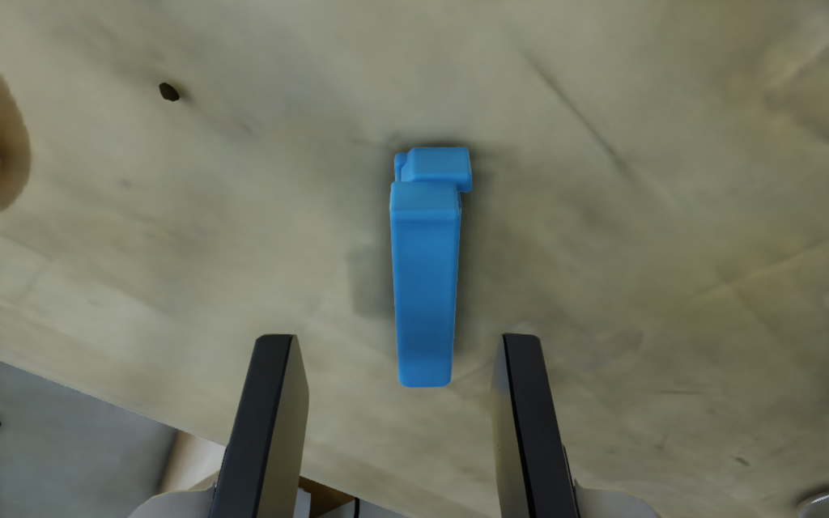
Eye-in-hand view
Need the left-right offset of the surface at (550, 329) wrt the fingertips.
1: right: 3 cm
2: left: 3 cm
1: right: 3 cm
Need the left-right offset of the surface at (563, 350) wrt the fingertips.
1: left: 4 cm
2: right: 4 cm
2: right: 4 cm
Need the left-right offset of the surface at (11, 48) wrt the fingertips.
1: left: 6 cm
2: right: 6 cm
1: left: 6 cm
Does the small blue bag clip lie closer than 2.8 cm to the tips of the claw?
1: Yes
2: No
1: Yes
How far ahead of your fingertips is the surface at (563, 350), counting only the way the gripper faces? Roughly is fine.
2 cm
